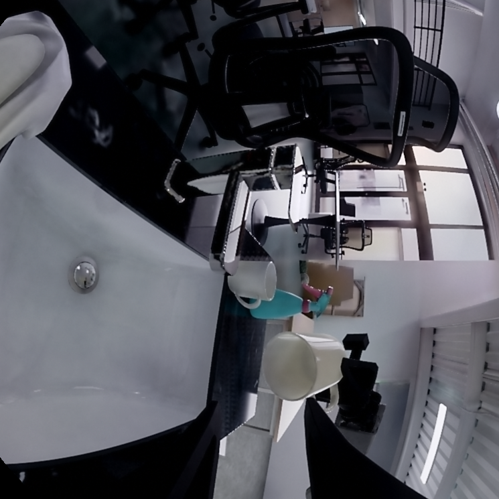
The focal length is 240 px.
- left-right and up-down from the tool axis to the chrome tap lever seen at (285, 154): Right 20 mm, up 122 mm.
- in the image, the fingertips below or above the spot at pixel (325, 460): Above.
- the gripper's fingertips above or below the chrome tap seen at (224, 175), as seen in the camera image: Below.
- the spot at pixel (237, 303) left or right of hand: Left.
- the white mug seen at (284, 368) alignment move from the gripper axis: Right 23 mm, down 150 mm.
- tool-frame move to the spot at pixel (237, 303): Left 68 mm, down 163 mm, forward 397 mm.
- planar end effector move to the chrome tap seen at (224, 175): Left 49 mm, up 100 mm.
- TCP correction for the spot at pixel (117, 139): Left 162 mm, up 148 mm.
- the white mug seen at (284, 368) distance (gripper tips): 237 mm.
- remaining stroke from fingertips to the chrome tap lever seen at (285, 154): 197 mm.
